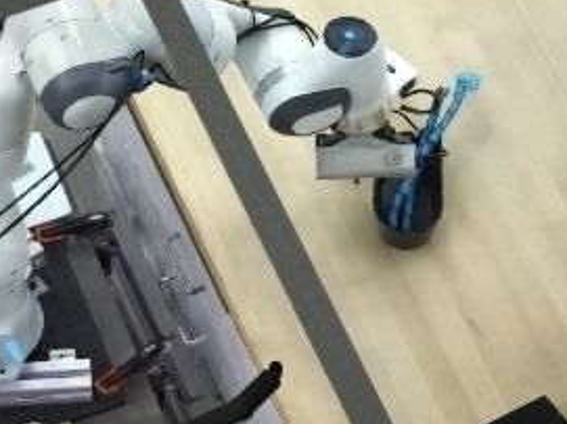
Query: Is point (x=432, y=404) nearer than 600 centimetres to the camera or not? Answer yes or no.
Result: Yes
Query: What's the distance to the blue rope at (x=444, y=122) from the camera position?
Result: 431 centimetres
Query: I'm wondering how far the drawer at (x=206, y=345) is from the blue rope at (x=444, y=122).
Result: 52 centimetres
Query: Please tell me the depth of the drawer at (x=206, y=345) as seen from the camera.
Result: 453 centimetres
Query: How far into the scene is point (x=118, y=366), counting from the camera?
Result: 433 centimetres
